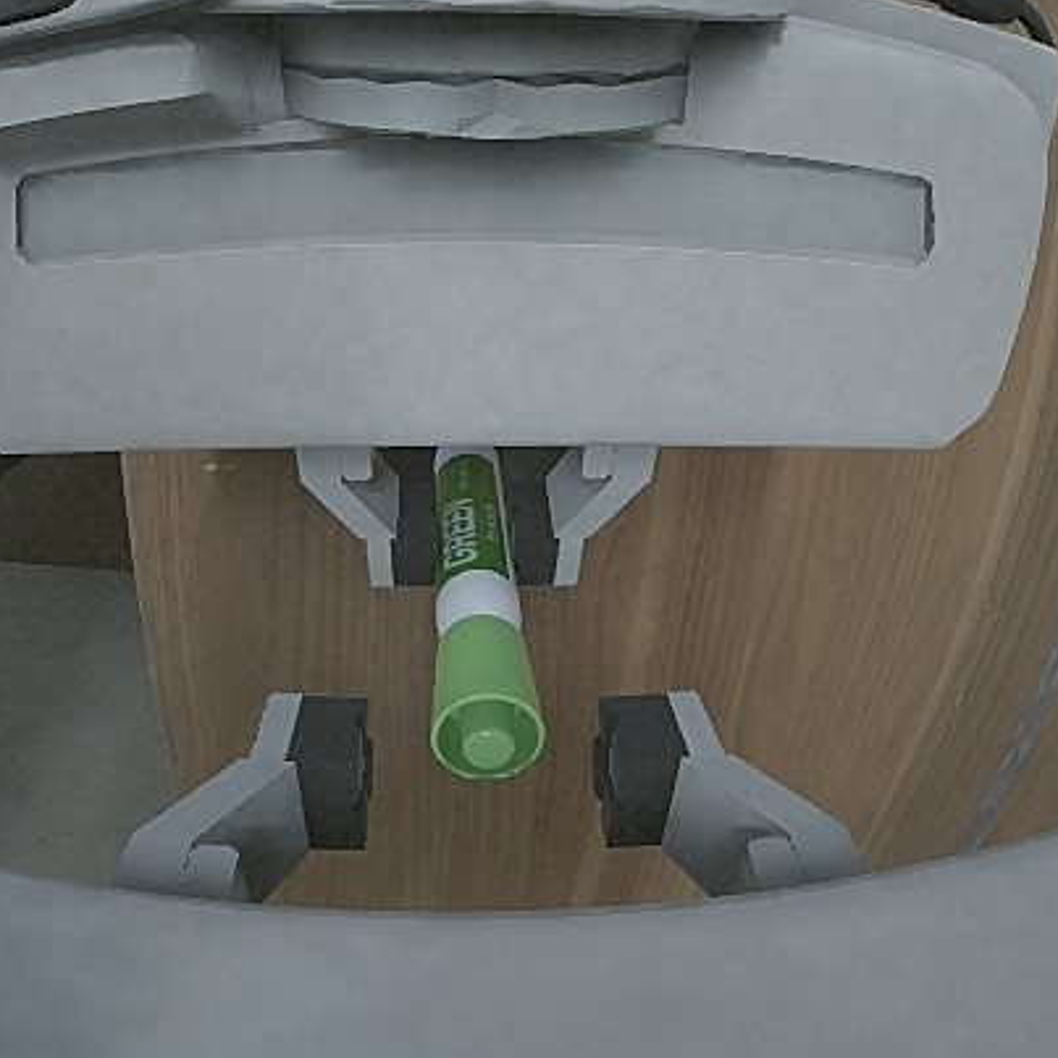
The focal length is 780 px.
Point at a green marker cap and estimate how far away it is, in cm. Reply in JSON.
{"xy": [479, 694], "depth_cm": 11.0}
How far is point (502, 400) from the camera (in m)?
0.12
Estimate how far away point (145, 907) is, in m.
0.06
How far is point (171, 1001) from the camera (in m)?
0.05
